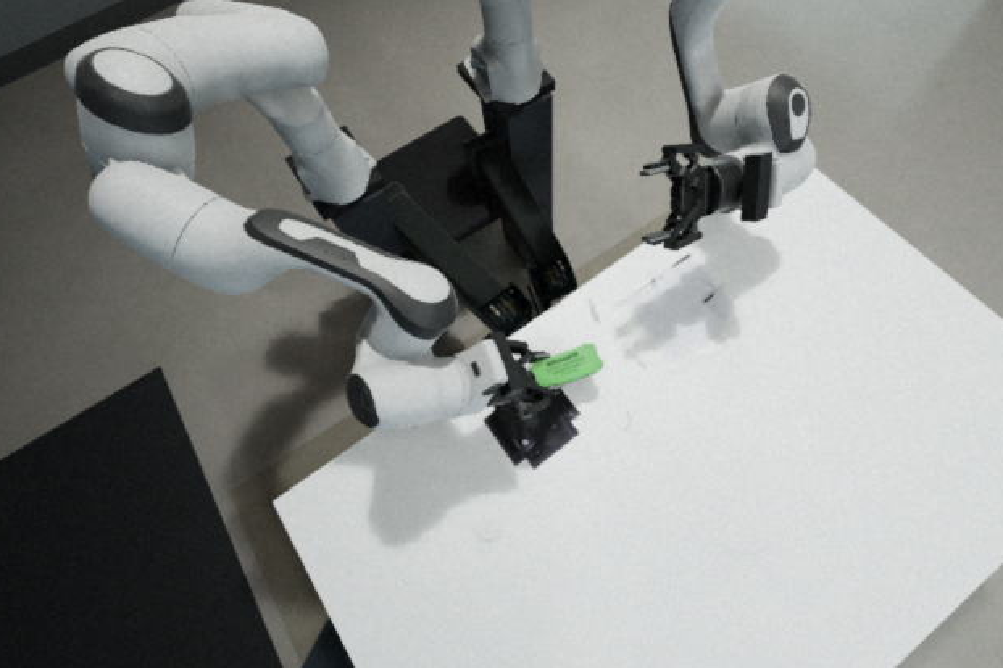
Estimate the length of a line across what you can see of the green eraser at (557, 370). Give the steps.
Actual size: about 11.7 cm
Edges: (535, 379), (598, 355)
Apparent size = sqrt((598 - 535)^2 + (379 - 355)^2) = 67 px
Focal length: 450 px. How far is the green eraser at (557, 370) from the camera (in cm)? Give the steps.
Depth = focal length * actual size / apparent size = 450 * 11.7 / 67 = 78.6 cm
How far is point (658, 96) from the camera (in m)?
2.016
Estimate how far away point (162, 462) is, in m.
1.609
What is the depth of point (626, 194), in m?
1.859
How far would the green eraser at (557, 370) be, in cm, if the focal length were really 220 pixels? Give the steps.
Depth = focal length * actual size / apparent size = 220 * 11.7 / 67 = 38.4 cm
